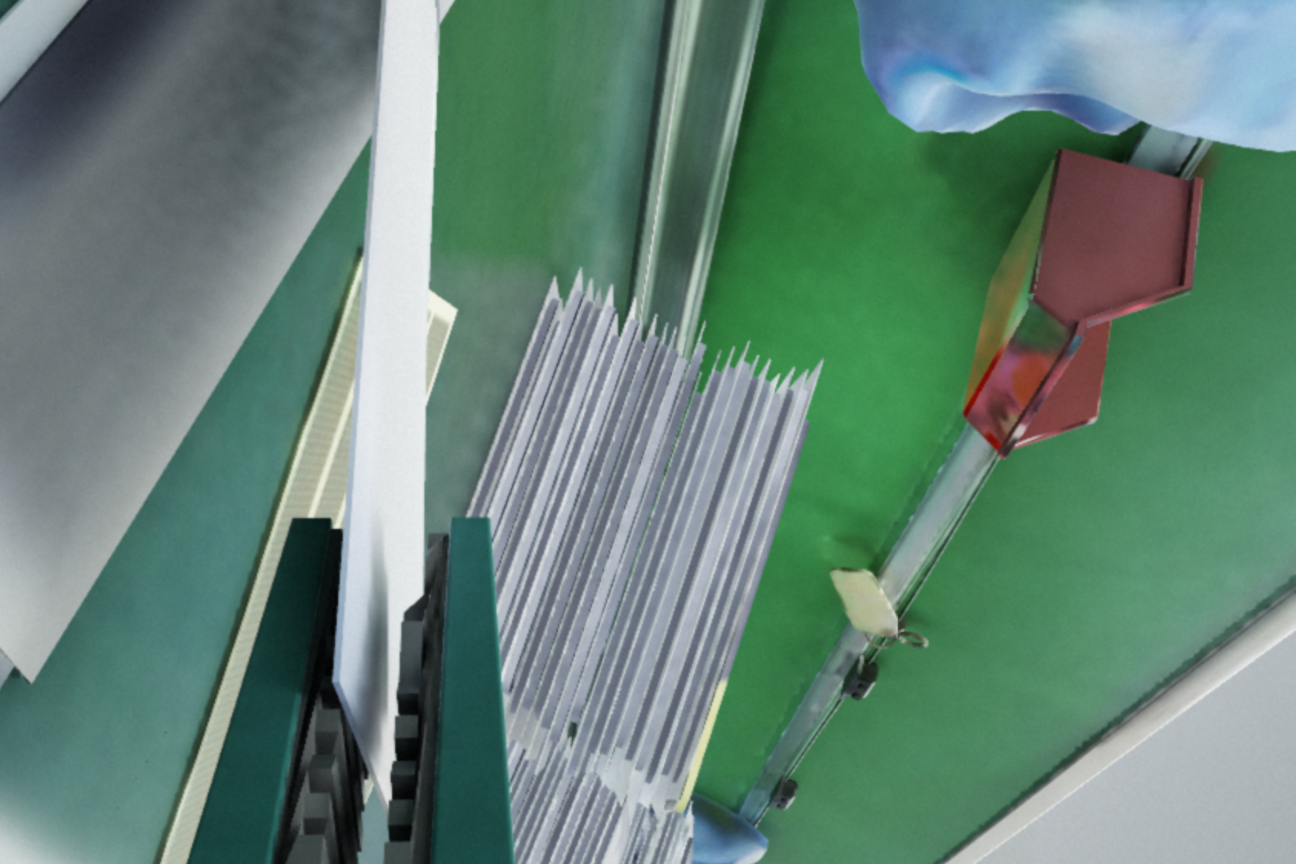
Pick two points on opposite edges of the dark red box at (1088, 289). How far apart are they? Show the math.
Physical size: about 15.3 cm
Endpoints: (1002, 458), (1149, 170)
Size in the image = sqrt((1149 - 1002)^2 + (458 - 170)^2) = 323 px
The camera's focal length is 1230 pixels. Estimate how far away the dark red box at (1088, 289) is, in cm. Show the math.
Depth = focal length * physical size / size in the image = 1230 * 15.3 / 323 = 58.3 cm
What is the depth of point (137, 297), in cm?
18.9
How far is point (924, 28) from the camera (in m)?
0.43
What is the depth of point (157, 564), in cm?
23.2
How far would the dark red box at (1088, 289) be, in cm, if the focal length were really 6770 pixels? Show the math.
Depth = focal length * physical size / size in the image = 6770 * 15.3 / 323 = 320.7 cm
